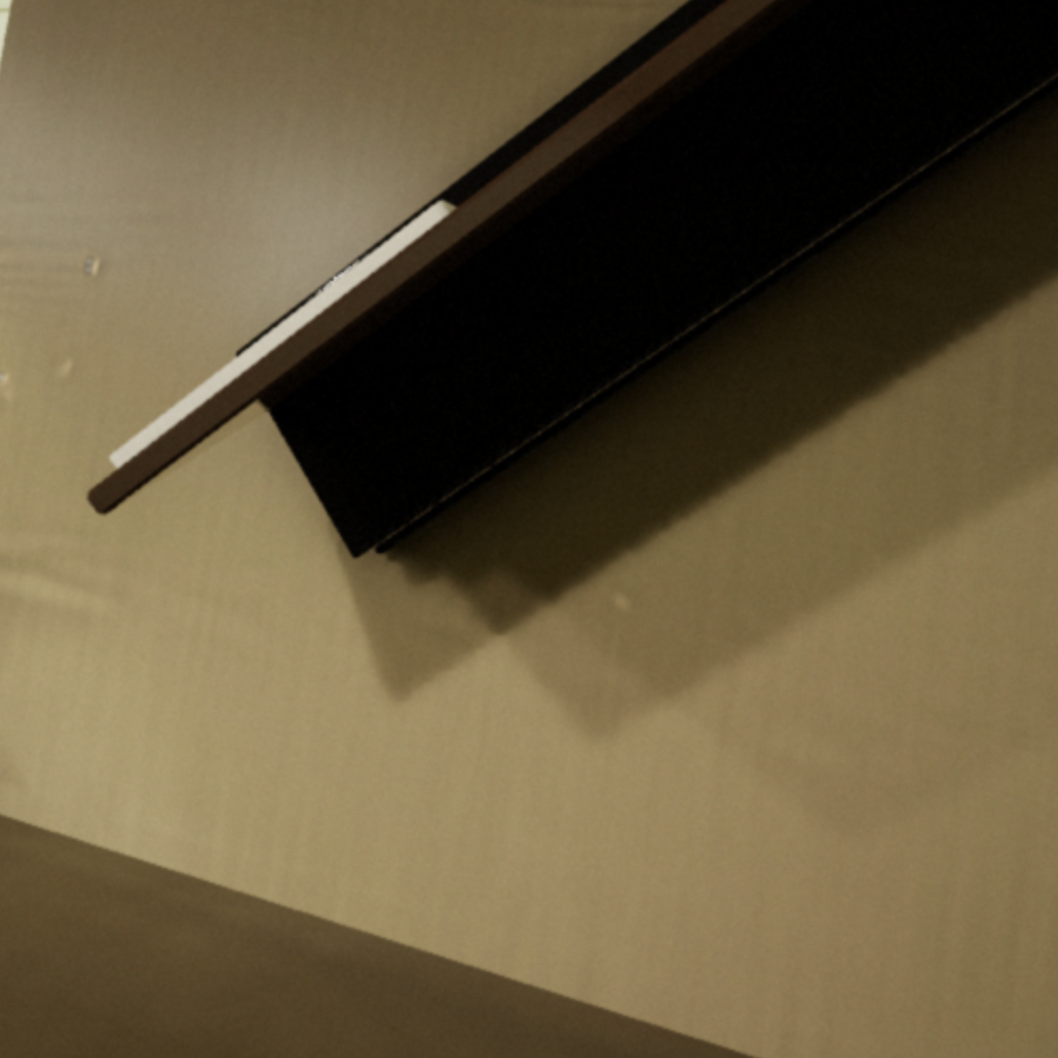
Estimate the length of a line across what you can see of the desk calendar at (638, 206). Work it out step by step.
Physical size ≈ 7.3 cm
Edge pixels: (557, 101), (725, 318)
Apparent size = √((725 − 557)² + (318 − 101)²) = 274 px
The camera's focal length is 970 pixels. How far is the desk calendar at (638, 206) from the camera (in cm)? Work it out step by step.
Depth = focal length × physical size ÷ apparent size = 970 × 7.3 ÷ 274 = 25.8 cm
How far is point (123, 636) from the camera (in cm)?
31.5
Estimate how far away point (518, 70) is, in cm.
29.1
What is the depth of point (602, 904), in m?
0.255
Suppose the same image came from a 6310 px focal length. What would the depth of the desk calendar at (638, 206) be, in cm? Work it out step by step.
Depth = focal length × physical size ÷ apparent size = 6310 × 7.3 ÷ 274 = 168.1 cm
